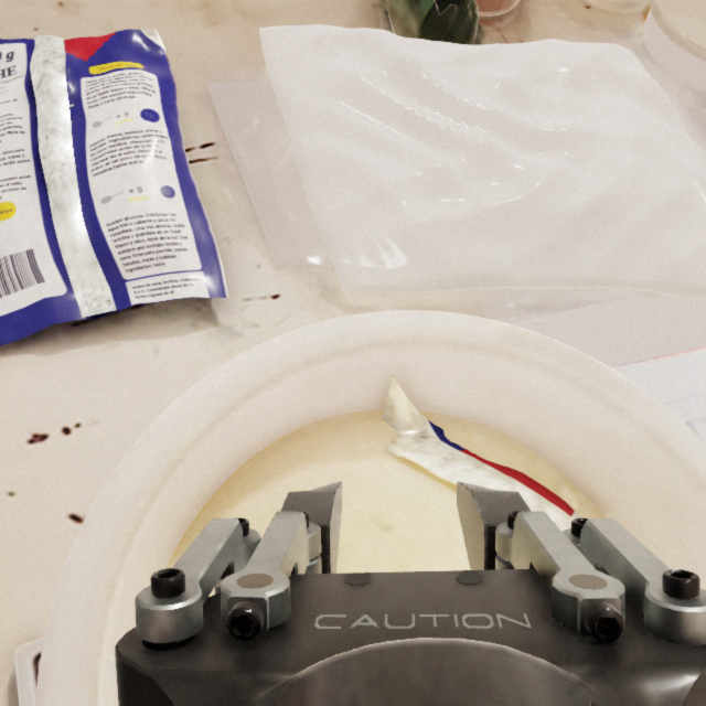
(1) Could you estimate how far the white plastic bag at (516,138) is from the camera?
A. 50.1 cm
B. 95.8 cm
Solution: A. 50.1 cm
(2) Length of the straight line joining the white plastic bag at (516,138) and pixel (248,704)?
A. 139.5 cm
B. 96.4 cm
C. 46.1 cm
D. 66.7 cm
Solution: C. 46.1 cm
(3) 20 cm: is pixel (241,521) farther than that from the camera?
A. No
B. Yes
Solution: A. No
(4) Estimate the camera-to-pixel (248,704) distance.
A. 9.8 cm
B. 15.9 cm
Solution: A. 9.8 cm
